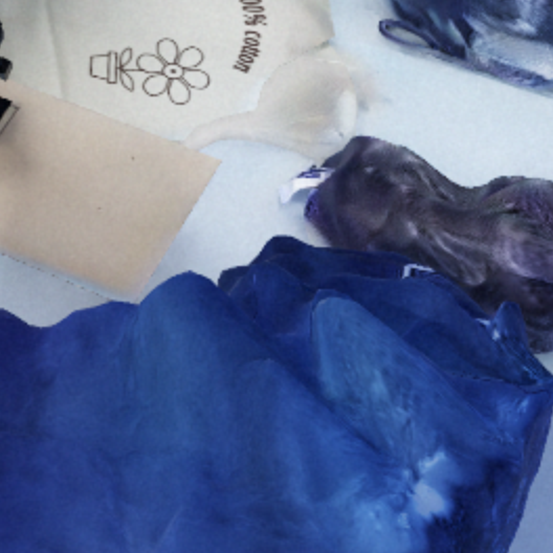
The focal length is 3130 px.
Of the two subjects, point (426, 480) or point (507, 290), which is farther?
point (507, 290)

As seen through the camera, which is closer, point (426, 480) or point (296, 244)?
point (426, 480)

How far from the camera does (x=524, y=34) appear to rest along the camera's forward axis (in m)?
4.846

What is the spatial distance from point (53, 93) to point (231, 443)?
39.53 inches

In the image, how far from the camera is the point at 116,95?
4692 mm

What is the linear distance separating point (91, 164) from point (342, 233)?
0.376 meters

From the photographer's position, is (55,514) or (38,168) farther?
(38,168)

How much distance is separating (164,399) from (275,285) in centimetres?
30.2

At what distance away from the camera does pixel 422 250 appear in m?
4.402

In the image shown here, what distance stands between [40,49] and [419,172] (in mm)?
624

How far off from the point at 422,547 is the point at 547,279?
79.6cm

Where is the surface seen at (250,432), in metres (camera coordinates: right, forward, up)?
(-0.032, 3.834, -0.191)

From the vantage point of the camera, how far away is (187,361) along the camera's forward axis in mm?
3923

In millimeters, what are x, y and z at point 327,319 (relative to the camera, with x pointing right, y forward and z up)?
(65, 3986, -55)

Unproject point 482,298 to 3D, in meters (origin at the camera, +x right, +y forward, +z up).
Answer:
(0.291, 4.423, -0.031)

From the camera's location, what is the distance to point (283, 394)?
3.844 metres

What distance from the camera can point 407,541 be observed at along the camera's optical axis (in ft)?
12.128

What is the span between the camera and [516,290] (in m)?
4.416

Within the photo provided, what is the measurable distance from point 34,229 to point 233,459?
68.6 cm

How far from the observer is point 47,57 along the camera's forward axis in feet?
15.514

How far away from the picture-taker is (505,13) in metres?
4.823
